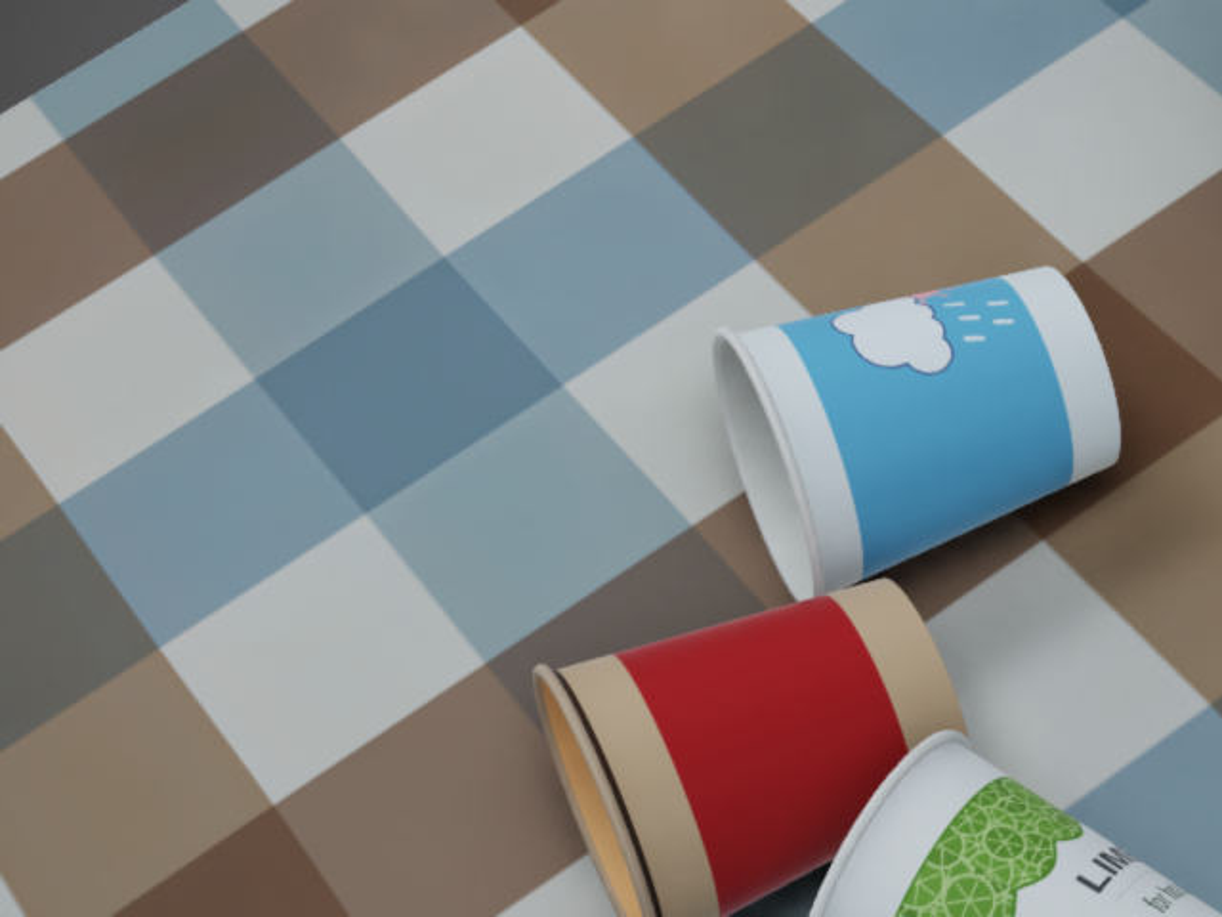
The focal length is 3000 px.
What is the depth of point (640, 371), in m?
0.796
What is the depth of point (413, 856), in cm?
71.6
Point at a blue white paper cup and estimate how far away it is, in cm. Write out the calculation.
Pixel: (946, 453)
Opposite edges: (889, 300), (956, 536)
Apparent size = sqrt((956 - 889)**2 + (536 - 300)**2) = 245 px
Physical size ~ 5.8 cm
Distance from the camera = focal length * physical size / apparent size = 3000 * 5.8 / 245 = 71.0 cm
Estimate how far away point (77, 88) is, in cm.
91.7
